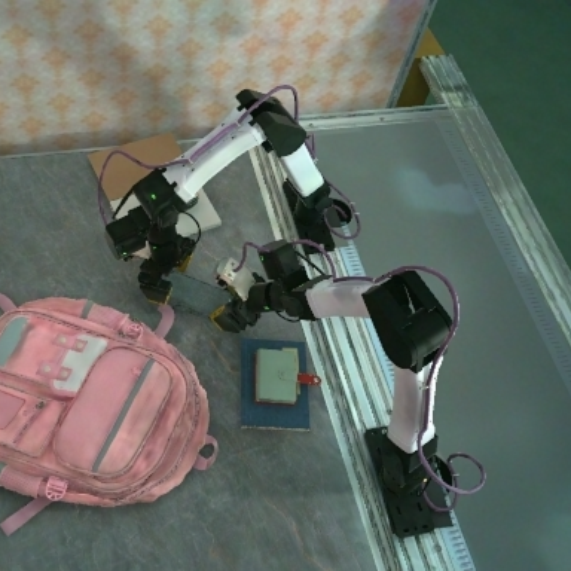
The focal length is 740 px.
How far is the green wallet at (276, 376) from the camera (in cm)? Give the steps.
Actual size ≈ 7.8 cm
Opposite edges: (256, 376), (297, 376)
Size in pixels = 297 - 256 = 41 px
Depth = focal length · actual size / size in pixels = 740 · 7.8 / 41 = 140.8 cm
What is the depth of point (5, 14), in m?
1.43
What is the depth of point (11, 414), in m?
1.28
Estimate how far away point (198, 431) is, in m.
1.31
